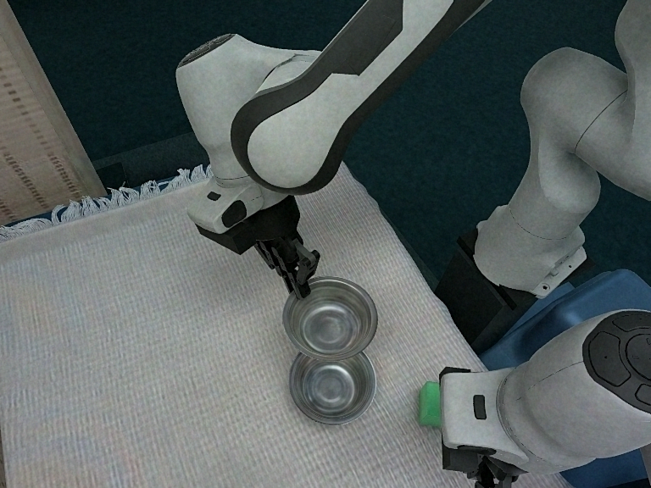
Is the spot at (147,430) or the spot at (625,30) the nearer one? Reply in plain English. Closer: the spot at (625,30)
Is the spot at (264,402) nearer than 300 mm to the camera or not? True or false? false
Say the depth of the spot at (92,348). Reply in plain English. I'd estimate 732 mm.
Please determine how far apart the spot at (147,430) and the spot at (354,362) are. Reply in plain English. Around 326 mm, point to point.
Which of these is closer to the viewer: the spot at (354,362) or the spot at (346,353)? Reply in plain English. It looks like the spot at (346,353) is nearer.
